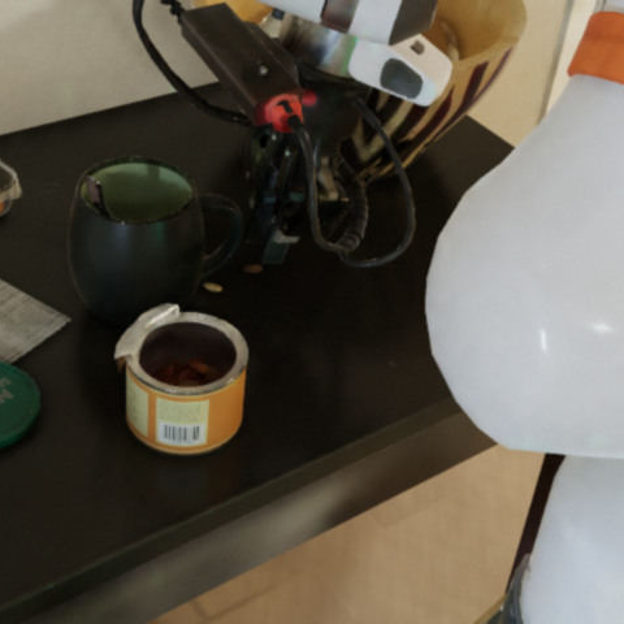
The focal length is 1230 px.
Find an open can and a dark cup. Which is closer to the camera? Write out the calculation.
Open can: pixel (163, 328), depth ≈ 88.7 cm
Dark cup: pixel (143, 204), depth ≈ 98.3 cm
Depths: 88.7 < 98.3
Answer: open can
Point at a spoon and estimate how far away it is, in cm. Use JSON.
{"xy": [94, 195], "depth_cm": 85.7}
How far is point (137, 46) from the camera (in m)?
1.194
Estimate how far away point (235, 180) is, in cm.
113.9
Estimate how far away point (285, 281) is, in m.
1.028
